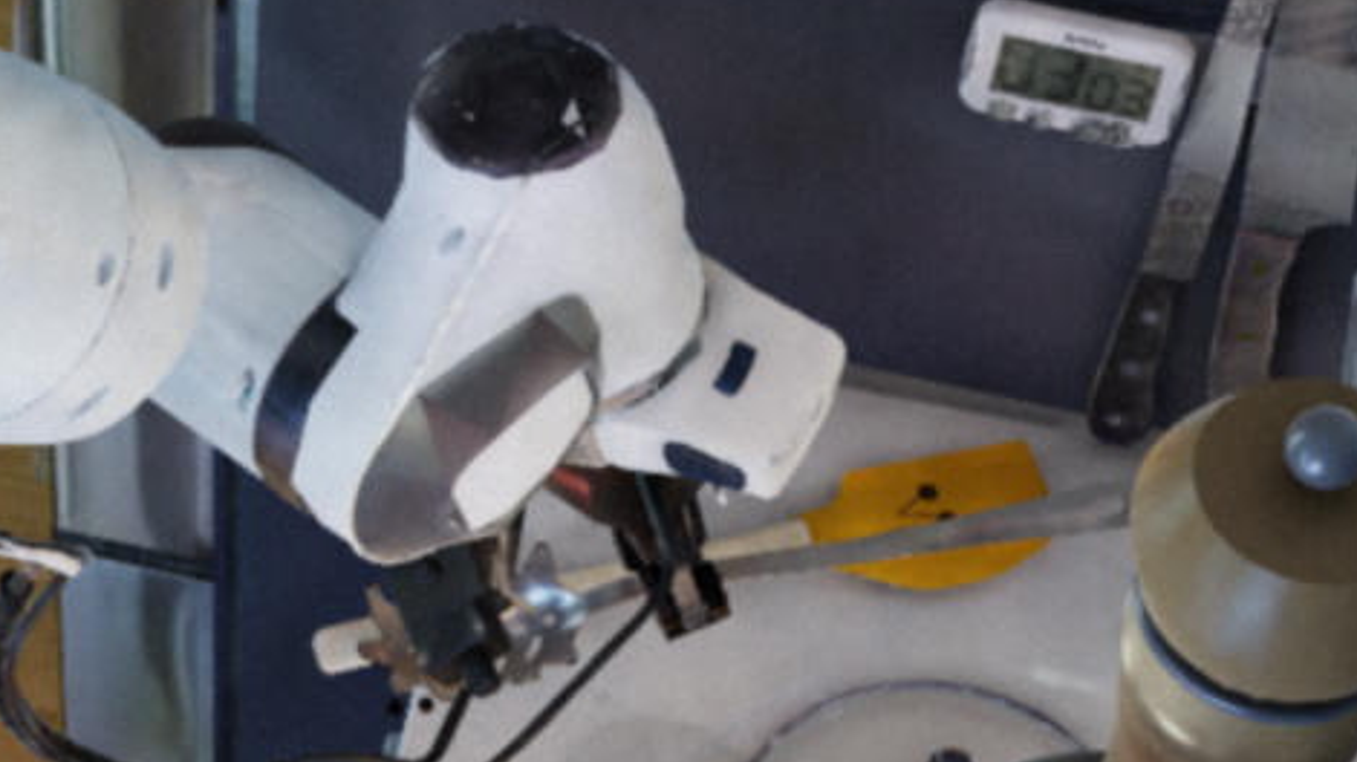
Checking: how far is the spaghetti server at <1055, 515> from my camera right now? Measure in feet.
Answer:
Roughly 6.2 feet.
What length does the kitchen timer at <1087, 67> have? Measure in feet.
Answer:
Roughly 0.3 feet.
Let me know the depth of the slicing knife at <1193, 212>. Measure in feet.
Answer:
Roughly 6.1 feet.
